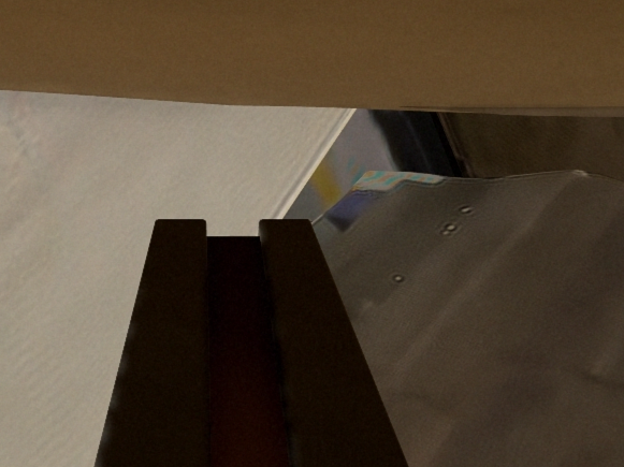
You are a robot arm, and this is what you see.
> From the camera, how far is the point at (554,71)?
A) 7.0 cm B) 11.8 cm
B
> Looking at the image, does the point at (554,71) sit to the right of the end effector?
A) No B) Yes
B
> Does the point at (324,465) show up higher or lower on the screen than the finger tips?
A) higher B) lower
B
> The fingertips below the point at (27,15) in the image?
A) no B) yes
B
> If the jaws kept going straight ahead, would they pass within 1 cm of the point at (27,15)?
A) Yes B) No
B
